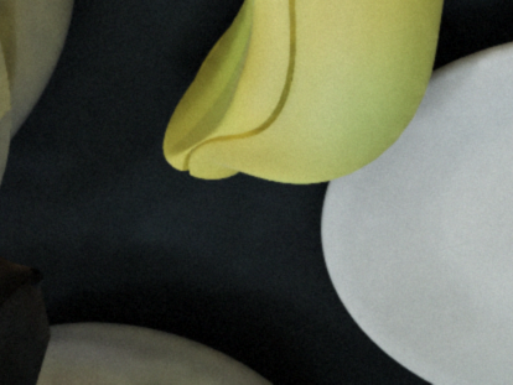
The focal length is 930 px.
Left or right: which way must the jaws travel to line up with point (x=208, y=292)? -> Should be left.
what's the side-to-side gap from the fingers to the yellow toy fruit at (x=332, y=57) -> Estimate: 5 mm to the right.
